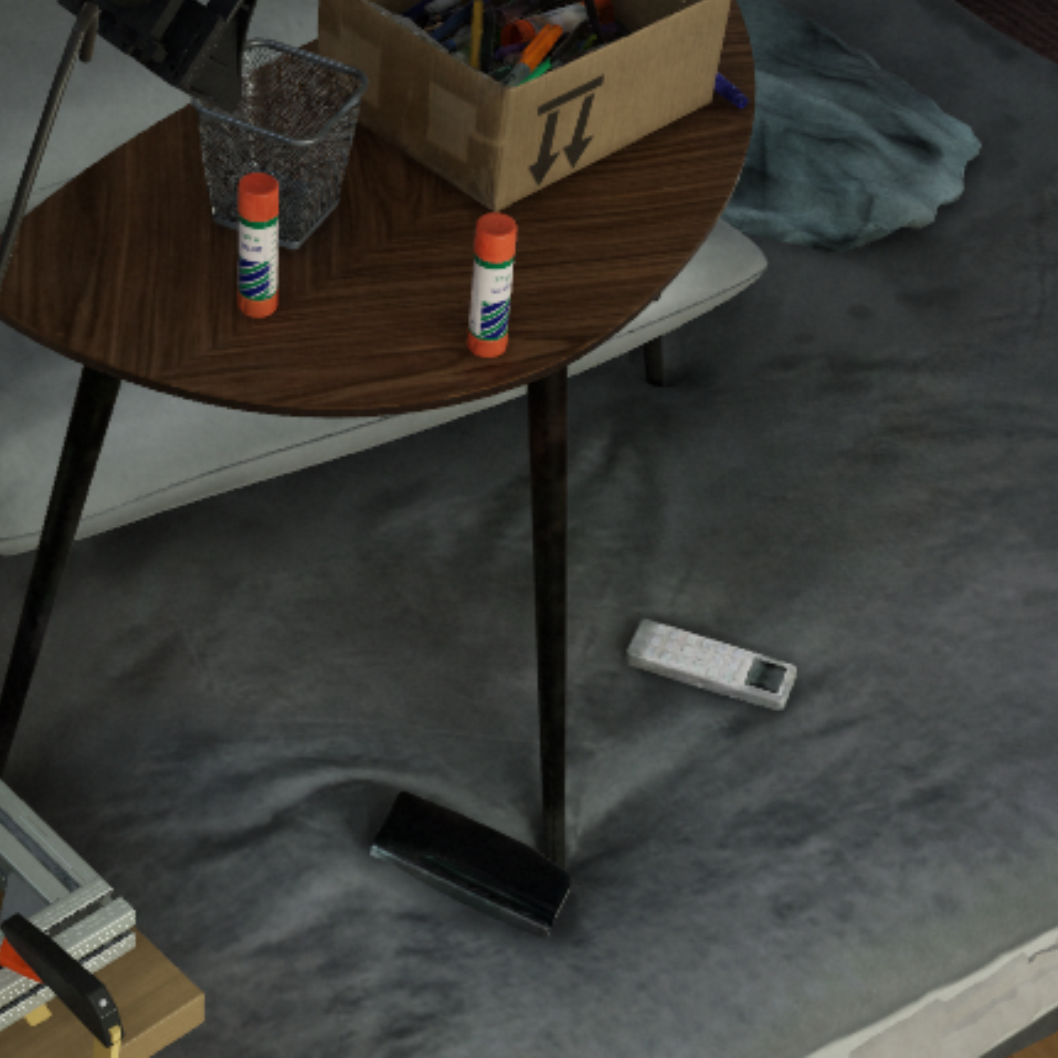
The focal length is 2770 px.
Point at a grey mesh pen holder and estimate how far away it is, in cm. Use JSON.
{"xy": [302, 205], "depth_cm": 199.6}
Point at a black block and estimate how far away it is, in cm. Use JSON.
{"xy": [489, 869], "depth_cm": 214.5}
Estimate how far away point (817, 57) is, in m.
3.041
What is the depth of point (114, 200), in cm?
198.7
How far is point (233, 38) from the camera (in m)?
1.687
